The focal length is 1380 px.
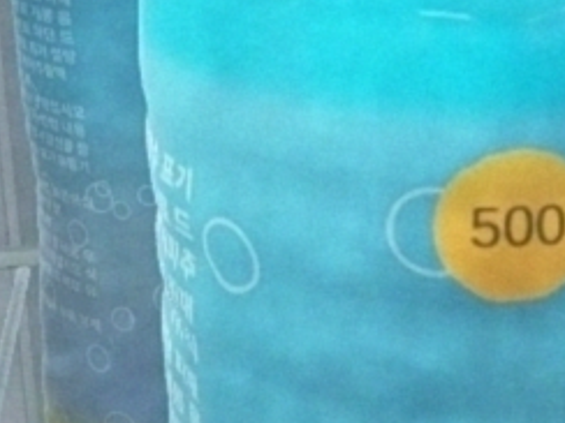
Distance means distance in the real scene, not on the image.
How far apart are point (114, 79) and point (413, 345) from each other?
16.7cm

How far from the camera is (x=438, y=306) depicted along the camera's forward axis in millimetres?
106

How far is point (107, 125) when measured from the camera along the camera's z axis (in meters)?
0.270

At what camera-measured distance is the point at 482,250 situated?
10.4 cm

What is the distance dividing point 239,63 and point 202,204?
0.014 metres

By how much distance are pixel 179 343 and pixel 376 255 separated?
29 mm

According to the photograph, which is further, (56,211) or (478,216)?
(56,211)

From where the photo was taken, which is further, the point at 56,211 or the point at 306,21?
the point at 56,211

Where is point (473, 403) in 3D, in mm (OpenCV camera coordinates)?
(15, 15, 109)

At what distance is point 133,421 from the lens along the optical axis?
293 millimetres

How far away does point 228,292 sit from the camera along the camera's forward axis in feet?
0.381

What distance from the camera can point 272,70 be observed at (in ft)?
0.347

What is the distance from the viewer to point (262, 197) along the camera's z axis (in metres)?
0.110

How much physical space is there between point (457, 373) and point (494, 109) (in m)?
0.022

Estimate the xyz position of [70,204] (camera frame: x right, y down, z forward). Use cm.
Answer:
(-4.3, -0.1, 28.3)

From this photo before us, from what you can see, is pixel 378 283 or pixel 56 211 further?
pixel 56 211

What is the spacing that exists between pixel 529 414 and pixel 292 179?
2.6 cm

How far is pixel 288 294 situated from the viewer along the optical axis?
0.112 meters

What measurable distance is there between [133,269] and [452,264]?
7.18 inches

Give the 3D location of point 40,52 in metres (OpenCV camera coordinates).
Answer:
(-0.047, -0.031, 0.271)

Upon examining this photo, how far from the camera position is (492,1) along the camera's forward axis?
9.8cm
